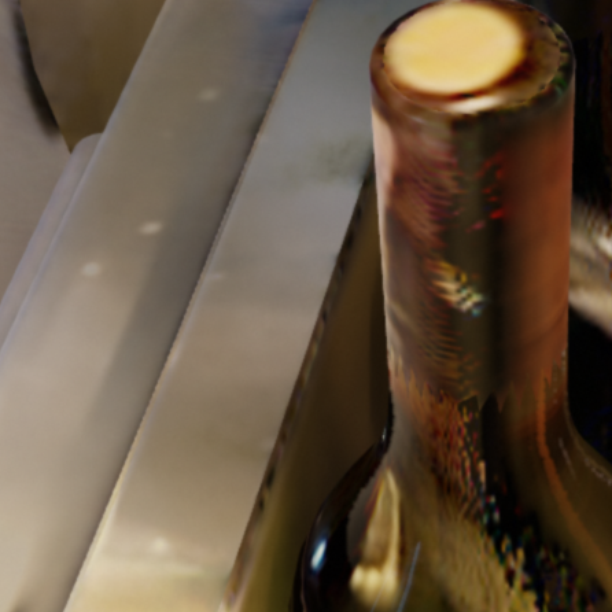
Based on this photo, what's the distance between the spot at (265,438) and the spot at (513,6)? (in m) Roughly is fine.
0.11m
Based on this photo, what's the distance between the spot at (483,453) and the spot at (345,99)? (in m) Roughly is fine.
0.13m
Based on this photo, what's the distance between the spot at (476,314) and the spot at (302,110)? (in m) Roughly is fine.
0.14m
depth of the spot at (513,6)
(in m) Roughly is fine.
0.27m
